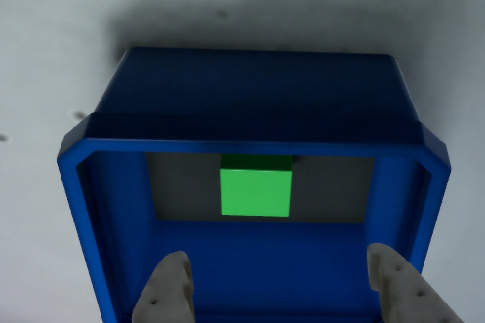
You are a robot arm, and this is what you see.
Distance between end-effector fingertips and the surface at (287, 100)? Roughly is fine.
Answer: Around 5 cm to the surface at (287, 100).
